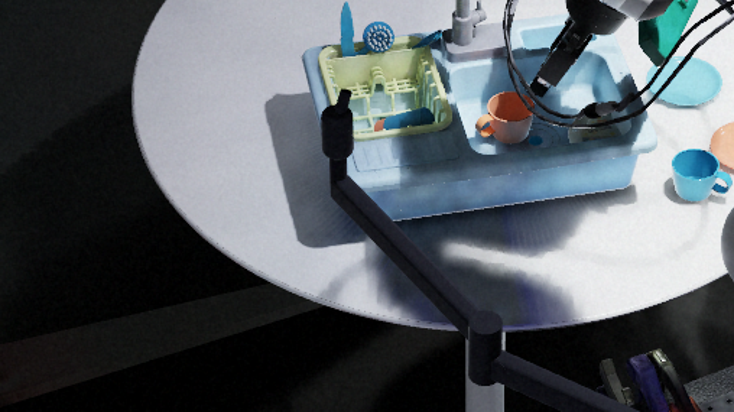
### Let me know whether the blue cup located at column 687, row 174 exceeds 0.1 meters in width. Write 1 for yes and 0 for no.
0

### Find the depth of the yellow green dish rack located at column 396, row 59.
approximately 3.46 meters

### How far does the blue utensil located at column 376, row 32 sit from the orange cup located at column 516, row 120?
approximately 0.21 meters

